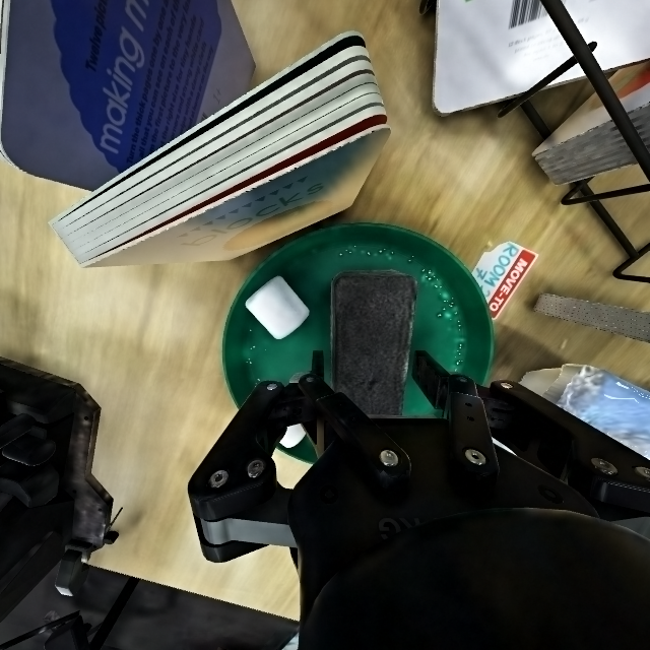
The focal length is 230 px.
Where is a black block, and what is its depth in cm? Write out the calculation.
Pixel: (356, 373)
Opposite edges: (331, 339), (411, 343)
Span in the image = √((411 - 331)² + (343 - 339)²) = 80 px
True span ≈ 4.9 cm
Depth = focal length × true span / span in the image = 230 × 4.9 / 80 = 14.1 cm
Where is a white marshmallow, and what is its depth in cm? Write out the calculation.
Pixel: (271, 310)
Opposite edges: (261, 288), (295, 328)
Span in the image = √((295 - 261)² + (328 - 288)²) = 52 px
True span ≈ 3.1 cm
Depth = focal length × true span / span in the image = 230 × 3.1 / 52 = 13.7 cm
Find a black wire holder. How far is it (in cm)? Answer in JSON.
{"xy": [620, 113], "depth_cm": 9.0}
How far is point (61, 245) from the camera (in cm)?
15.5
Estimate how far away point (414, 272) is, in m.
0.156
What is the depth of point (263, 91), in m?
0.051
